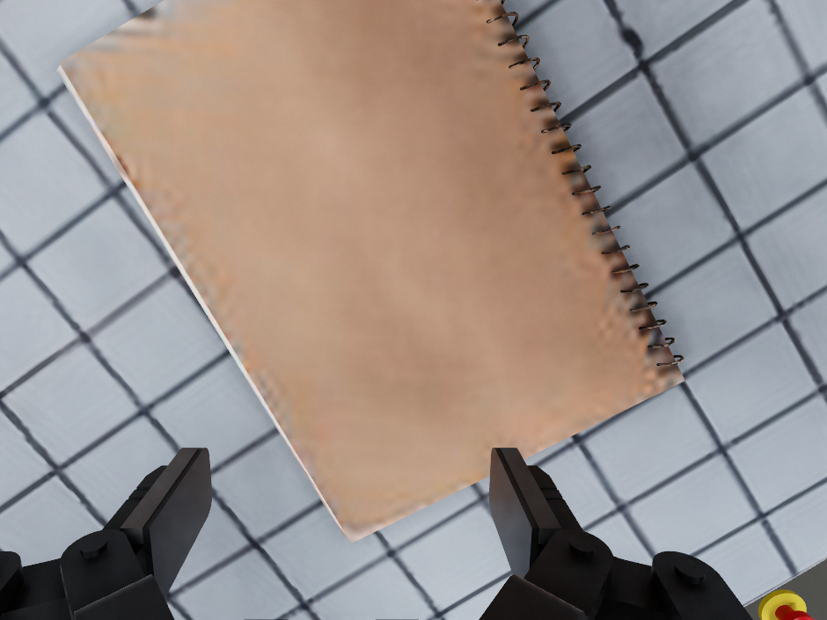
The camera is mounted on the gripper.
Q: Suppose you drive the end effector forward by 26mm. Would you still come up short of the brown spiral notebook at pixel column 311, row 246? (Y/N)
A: Y
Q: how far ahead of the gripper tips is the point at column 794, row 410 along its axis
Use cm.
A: approx. 5.1cm
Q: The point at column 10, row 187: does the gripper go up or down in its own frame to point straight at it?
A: up
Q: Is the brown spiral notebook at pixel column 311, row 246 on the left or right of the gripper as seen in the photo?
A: left
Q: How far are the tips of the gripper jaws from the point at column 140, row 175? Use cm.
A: approx. 12.6cm
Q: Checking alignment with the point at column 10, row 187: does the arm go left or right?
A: left
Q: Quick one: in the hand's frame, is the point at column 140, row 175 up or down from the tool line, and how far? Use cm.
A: up 9.1cm
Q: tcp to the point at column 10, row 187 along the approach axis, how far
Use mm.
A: approx. 52mm
